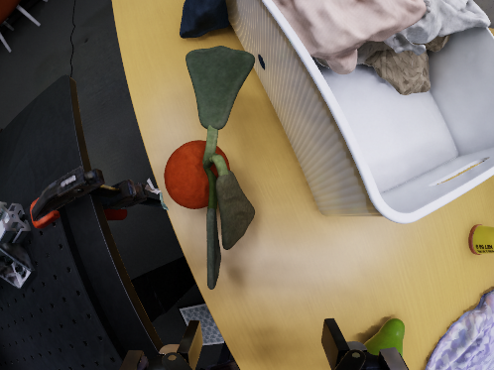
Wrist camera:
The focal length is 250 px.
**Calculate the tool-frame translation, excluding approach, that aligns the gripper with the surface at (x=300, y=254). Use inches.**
To line the gripper up with the surface at (x=300, y=254) in its own frame, it should move 1.9 in right and 0.5 in up.

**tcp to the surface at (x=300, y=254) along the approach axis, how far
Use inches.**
Measured along the approach axis, the fingertips are short of the surface at (x=300, y=254) by 4.8 in.

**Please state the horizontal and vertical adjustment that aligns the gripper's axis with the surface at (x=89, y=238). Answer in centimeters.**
To center the surface at (x=89, y=238) on the tool axis, the gripper moves 17.2 cm left and 4.9 cm up.

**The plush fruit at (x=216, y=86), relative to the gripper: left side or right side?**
To grasp the plush fruit at (x=216, y=86), the jaws have to slide left.

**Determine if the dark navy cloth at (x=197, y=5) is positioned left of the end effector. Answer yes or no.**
yes

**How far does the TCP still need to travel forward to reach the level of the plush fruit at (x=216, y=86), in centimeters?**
Looking down the gripper's axis, the fingertips are behind the plush fruit at (x=216, y=86) by 5.1 cm.

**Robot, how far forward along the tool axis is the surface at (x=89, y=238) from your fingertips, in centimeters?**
The forward distance from the fingertips along the gripper's axis to the surface at (x=89, y=238) is 4.7 cm.

